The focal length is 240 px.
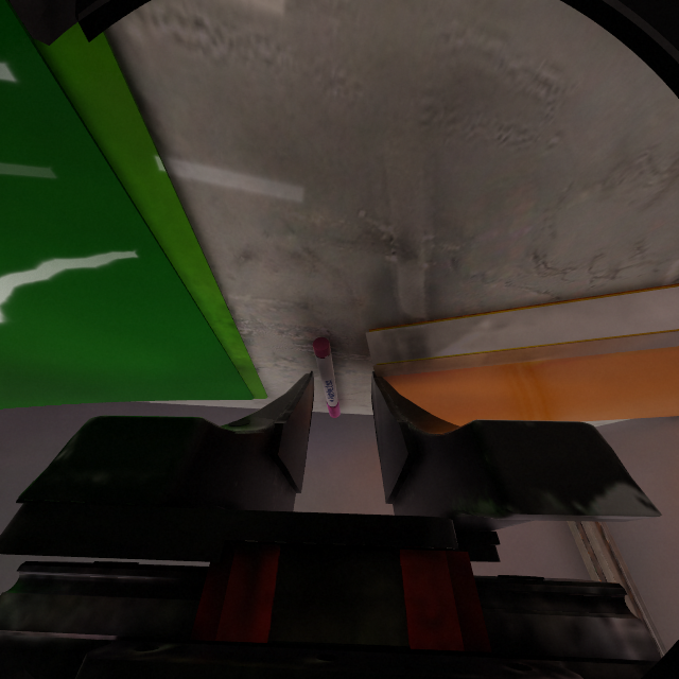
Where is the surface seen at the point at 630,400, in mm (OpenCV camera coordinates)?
(241, 51, 201)

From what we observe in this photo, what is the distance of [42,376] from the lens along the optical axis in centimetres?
15.2

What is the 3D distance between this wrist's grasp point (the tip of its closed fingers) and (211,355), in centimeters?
7.7

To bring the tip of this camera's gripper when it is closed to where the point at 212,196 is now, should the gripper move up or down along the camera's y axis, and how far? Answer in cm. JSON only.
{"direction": "up", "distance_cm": 6.1}

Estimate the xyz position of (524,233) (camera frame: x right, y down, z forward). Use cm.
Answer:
(6.3, -3.6, 8.2)

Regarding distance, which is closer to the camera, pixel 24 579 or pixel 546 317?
pixel 24 579

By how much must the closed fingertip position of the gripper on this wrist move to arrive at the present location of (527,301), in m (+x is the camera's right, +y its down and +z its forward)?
(0.085, -0.037, -0.036)

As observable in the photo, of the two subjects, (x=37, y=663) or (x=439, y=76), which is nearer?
(x=37, y=663)

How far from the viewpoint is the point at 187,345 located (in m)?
0.131

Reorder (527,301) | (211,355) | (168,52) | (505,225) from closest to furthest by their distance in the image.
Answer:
(168,52) → (505,225) → (527,301) → (211,355)

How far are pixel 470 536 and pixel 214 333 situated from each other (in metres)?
0.129

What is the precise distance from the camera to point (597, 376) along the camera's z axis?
15.1cm

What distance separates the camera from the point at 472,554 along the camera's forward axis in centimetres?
6.6

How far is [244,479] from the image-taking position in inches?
2.31

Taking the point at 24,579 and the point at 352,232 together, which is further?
the point at 352,232

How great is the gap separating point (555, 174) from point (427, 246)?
36 mm

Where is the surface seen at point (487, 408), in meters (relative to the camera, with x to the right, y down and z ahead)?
(0.131, 0.061, 0.214)

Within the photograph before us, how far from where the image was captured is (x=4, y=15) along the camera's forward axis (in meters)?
0.041

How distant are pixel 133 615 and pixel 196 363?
0.445 feet

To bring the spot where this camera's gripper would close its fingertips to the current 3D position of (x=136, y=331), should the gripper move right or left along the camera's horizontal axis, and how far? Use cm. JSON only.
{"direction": "left", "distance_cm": 10.1}

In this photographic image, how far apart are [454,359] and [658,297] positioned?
0.084m

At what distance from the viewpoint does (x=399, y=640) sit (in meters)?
0.025

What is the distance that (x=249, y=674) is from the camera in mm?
23

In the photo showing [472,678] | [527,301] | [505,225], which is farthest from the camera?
[527,301]

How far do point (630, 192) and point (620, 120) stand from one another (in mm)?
25

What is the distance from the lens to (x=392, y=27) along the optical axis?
45 millimetres

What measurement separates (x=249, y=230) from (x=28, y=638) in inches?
3.45
